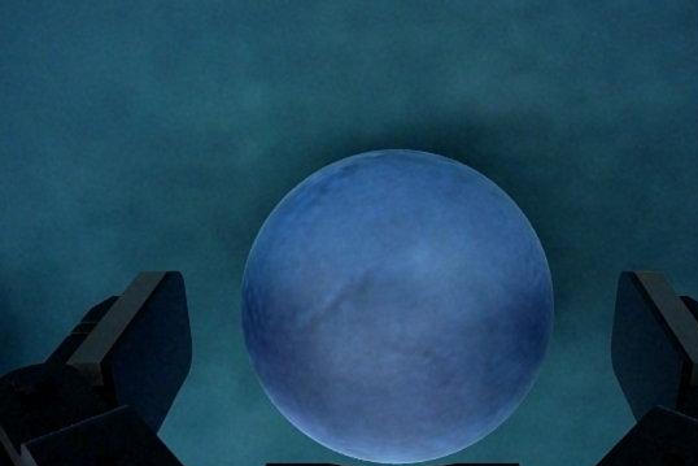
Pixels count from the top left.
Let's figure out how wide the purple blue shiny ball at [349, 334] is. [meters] 0.057 meters
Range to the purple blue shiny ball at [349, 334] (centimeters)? 12.5 centimeters
